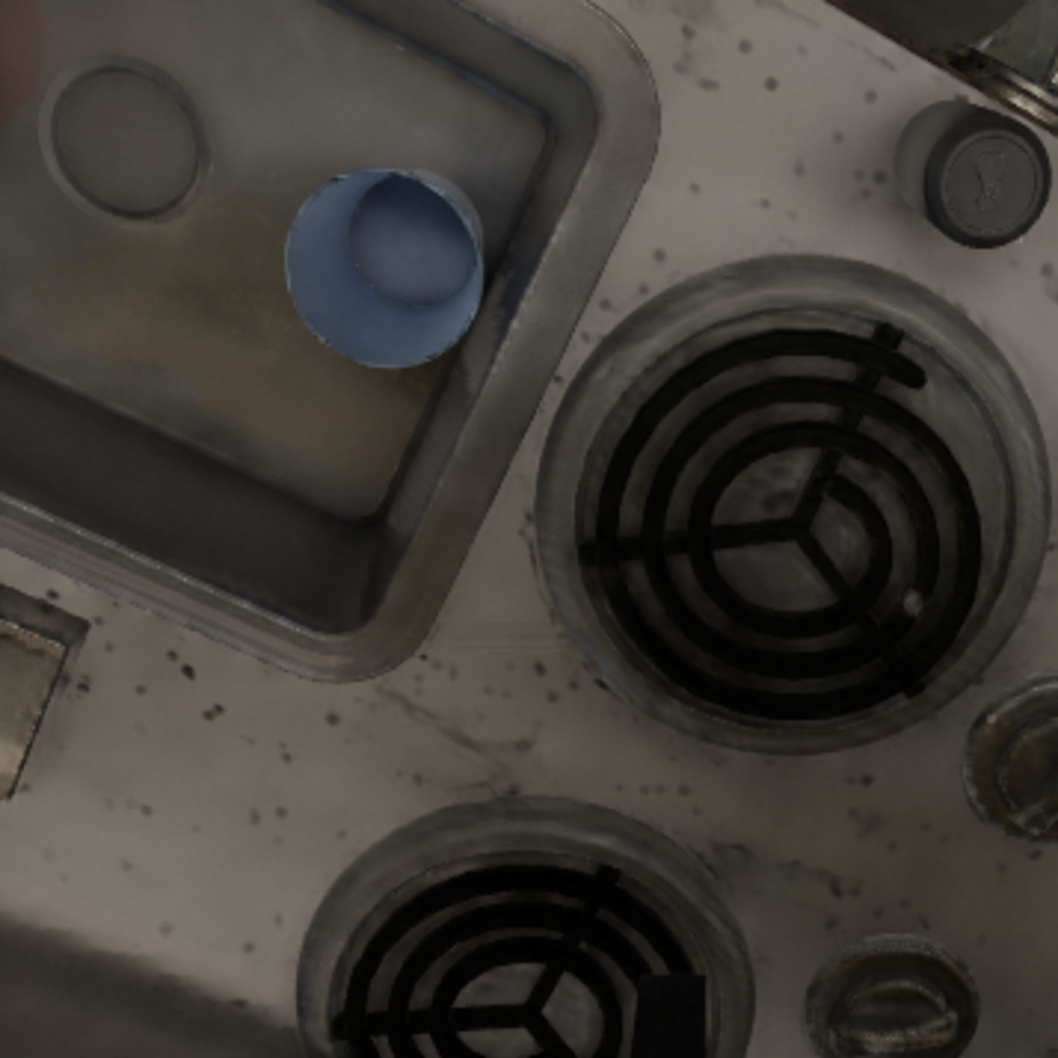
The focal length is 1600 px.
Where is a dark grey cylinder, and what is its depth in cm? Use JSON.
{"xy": [973, 161], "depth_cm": 33.8}
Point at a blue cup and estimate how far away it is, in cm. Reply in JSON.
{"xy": [383, 259], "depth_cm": 45.3}
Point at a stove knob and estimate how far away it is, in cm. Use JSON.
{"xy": [1050, 783], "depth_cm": 44.3}
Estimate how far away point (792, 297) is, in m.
0.389
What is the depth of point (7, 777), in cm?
42.3
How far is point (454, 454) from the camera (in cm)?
41.1
